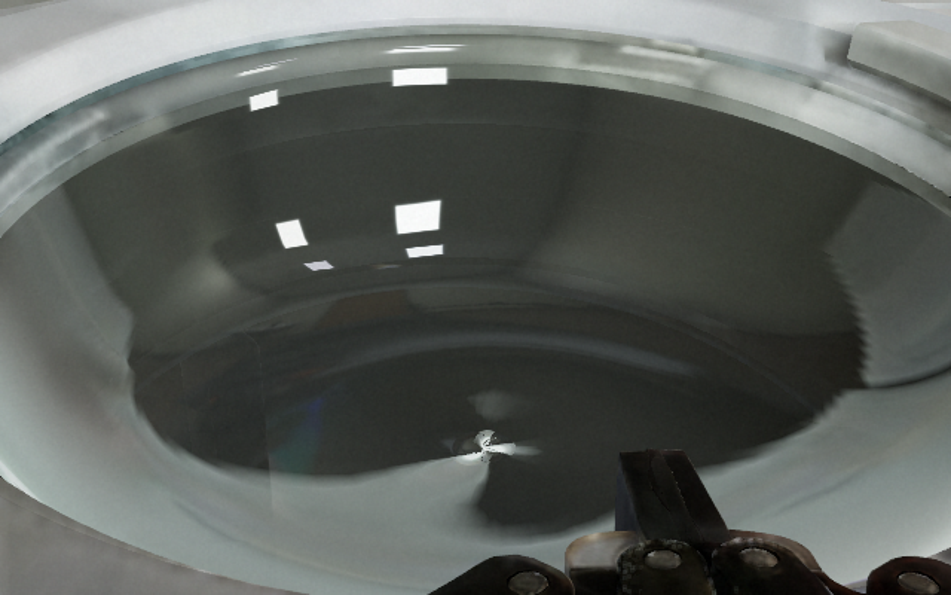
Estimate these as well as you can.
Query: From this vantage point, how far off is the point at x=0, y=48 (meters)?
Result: 0.394
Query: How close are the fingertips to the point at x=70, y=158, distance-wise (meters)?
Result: 0.319
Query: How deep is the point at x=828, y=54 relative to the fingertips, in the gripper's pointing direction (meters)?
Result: 0.306
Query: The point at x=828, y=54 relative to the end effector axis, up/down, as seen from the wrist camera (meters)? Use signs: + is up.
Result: 0.081
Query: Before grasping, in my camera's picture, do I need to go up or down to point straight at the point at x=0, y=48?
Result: up
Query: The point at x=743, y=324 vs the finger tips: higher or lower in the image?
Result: higher
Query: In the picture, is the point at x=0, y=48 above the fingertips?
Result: yes
